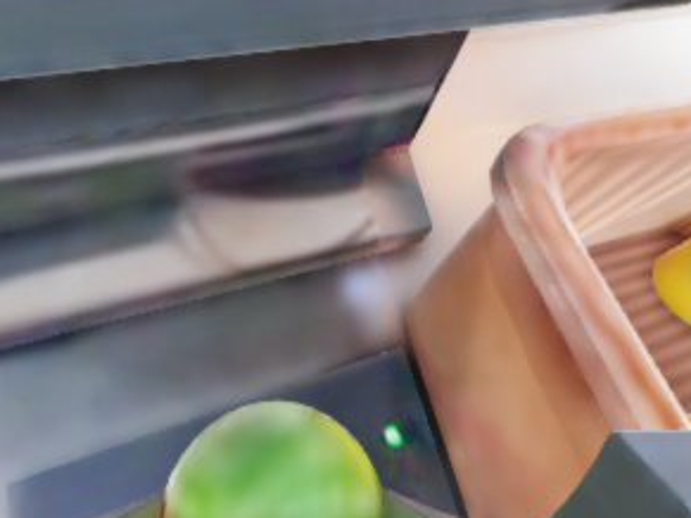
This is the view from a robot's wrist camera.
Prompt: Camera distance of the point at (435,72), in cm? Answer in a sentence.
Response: From where the picture was taken, the point at (435,72) is about 27.9 centimetres away.

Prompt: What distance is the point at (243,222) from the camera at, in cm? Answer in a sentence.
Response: In this image, the depth of the point at (243,222) is roughly 29.0 centimetres.

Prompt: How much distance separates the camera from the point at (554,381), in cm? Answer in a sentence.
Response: The distance between the lens and the point at (554,381) is 15.9 centimetres.

